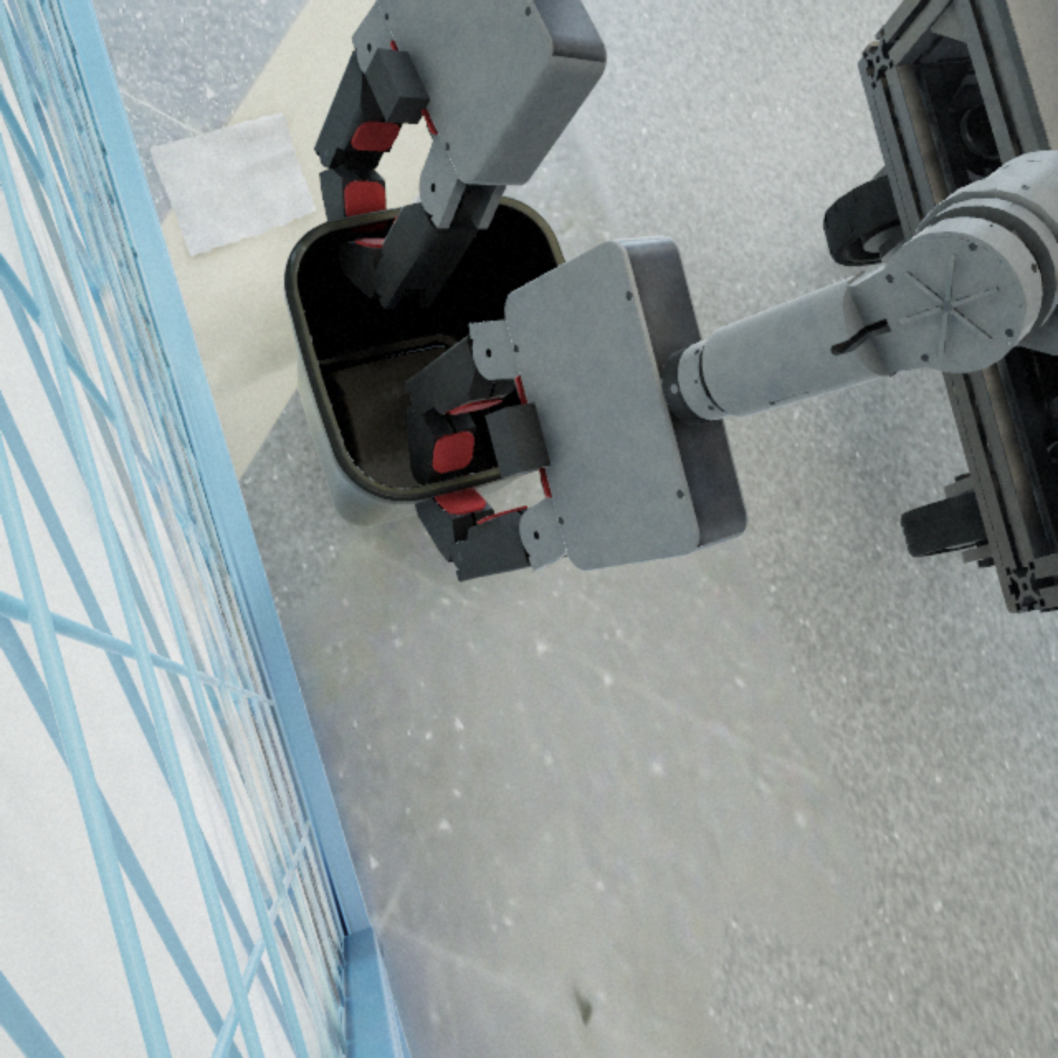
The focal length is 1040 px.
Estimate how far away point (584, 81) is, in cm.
60.6
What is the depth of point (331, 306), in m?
0.897
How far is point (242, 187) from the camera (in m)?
1.059
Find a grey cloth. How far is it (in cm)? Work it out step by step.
Position in the image: (233, 169)
Edge pixels: (172, 201), (297, 160)
Size in the image = √((297 - 172)² + (201 - 160)²) = 132 px
True size ≈ 13.3 cm
Distance = focal length × true size / size in the image = 1040 × 13.3 / 132 = 104.8 cm
